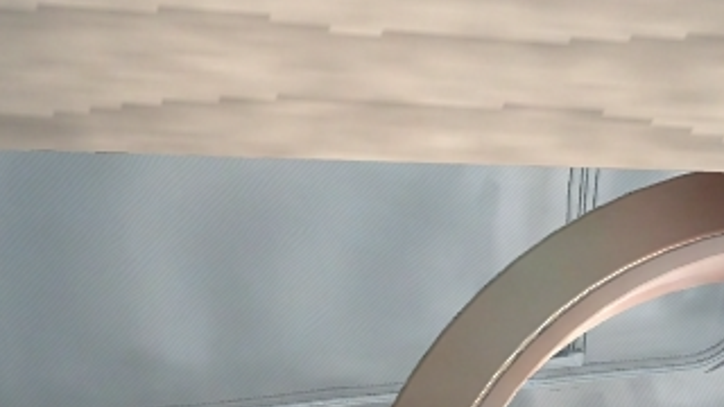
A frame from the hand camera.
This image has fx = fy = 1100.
Based on this photo, what's the distance between the spot at (614, 188) and the spot at (53, 267)? Give it in cm. Format: JSON
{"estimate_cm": 23.6}

Let me know how far beyond the spot at (37, 53) the spot at (53, 267) sits along the viewing direction. Give it in cm. Format: JSON
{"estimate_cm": 39.0}

Assess if the spot at (614, 188) is at a larger distance from the camera than the spot at (616, 136). Format: JSON
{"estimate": true}

Distance of the spot at (333, 328) relative to the spot at (616, 136)? Give it in cm. Format: JSON
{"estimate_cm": 42.2}

Can you tell how far the spot at (406, 66) is from the camera? Give it in cm. Format: JSON
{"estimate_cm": 6.3}

